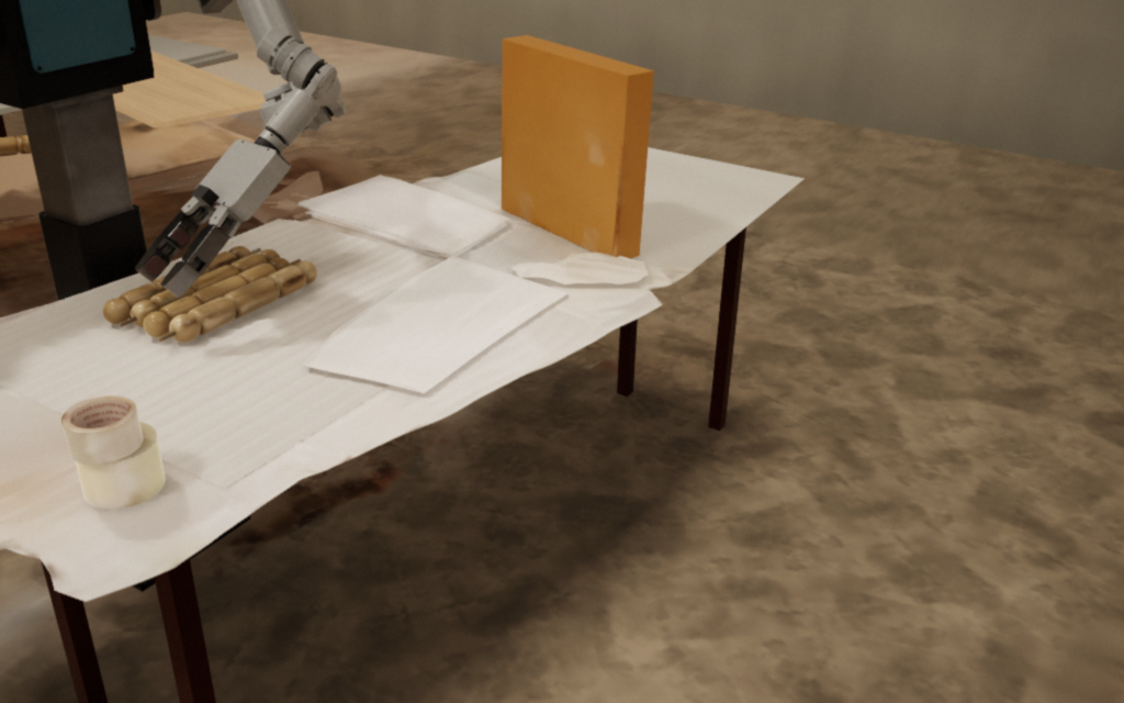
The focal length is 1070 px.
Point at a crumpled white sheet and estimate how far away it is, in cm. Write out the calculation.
Position in the image: (610, 265)
Endpoints: (510, 268), (645, 268)
Span in pixels = 645 − 510 = 135 px
Physical span ≈ 26.3 cm
Distance from the camera = focal length × physical span ÷ span in pixels = 1070 × 26.3 ÷ 135 = 208.5 cm
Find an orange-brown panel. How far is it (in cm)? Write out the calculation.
Position in the image: (585, 125)
Endpoints: (564, 238), (579, 49)
Span in pixels = √((579 − 564)² + (238 − 49)²) = 190 px
Physical span ≈ 38.6 cm
Distance from the camera = focal length × physical span ÷ span in pixels = 1070 × 38.6 ÷ 190 = 217.4 cm
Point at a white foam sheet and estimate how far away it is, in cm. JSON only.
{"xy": [411, 350], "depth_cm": 177.8}
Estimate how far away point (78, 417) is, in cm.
138.9
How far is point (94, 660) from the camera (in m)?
1.935
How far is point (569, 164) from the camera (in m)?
2.165
